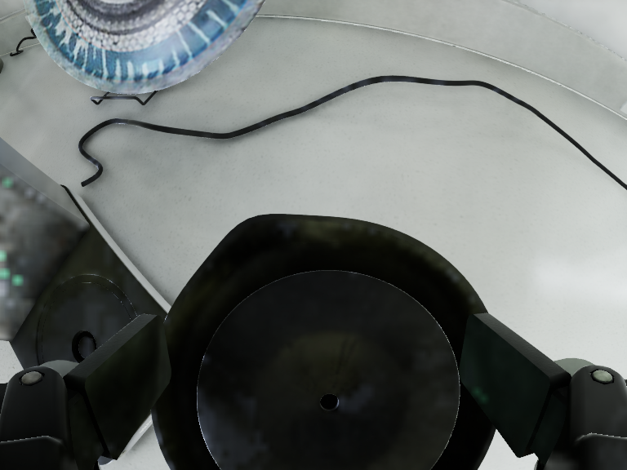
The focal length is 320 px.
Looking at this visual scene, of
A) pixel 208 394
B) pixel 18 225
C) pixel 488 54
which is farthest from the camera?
pixel 488 54

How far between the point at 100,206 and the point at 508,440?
0.40 meters

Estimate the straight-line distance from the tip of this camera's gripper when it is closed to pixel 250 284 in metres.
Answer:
0.04

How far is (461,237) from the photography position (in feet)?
0.98

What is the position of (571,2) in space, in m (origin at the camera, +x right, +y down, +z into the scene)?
(0.355, -0.321, 0.256)

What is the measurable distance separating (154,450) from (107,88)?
0.46 metres

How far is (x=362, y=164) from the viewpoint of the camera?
0.32 metres

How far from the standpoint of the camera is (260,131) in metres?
0.34

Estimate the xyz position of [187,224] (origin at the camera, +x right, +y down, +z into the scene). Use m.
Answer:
(-0.126, -0.010, 0.304)

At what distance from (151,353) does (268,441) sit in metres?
0.05

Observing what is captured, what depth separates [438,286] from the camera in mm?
121

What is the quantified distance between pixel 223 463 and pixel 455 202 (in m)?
0.31

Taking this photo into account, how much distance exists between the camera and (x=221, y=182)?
12.56 inches

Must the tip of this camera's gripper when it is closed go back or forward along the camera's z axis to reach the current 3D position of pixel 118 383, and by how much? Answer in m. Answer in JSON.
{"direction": "back", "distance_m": 0.040}

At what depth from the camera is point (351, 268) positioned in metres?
0.13

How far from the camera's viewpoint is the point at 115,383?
0.177 ft

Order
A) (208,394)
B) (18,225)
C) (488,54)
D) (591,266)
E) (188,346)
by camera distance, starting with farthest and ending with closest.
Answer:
(488,54) > (591,266) > (18,225) > (188,346) > (208,394)

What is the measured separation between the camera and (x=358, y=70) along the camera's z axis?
14.58 inches

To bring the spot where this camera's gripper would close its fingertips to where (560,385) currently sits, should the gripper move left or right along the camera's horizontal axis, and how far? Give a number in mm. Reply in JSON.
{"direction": "right", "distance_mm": 46}

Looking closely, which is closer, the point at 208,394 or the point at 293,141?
the point at 208,394

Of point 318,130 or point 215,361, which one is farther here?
point 318,130

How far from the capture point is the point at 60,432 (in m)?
0.03

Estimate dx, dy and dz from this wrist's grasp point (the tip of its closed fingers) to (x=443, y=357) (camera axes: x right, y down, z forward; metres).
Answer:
(0.044, 0.012, 0.004)

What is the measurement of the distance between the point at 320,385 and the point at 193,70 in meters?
0.38

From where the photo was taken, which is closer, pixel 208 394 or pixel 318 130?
pixel 208 394

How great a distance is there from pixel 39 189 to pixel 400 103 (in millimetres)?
383

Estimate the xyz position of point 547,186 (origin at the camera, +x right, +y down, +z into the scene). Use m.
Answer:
(0.286, -0.059, 0.318)
